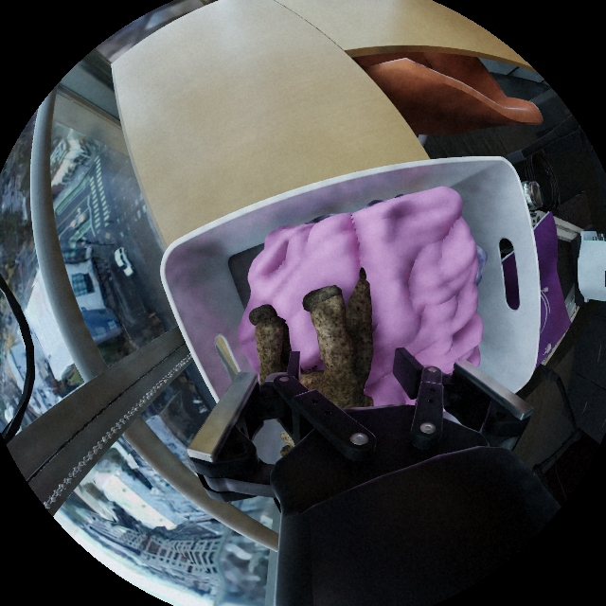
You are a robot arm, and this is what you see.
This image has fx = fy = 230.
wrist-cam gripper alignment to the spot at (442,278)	80 mm right, then 62 mm up
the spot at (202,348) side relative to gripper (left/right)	Left
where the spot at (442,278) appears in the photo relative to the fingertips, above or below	Above
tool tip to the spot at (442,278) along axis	8 mm
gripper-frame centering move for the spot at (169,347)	229 mm left, then 45 mm down
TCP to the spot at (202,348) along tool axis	20 mm
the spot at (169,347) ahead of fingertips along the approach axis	107 mm
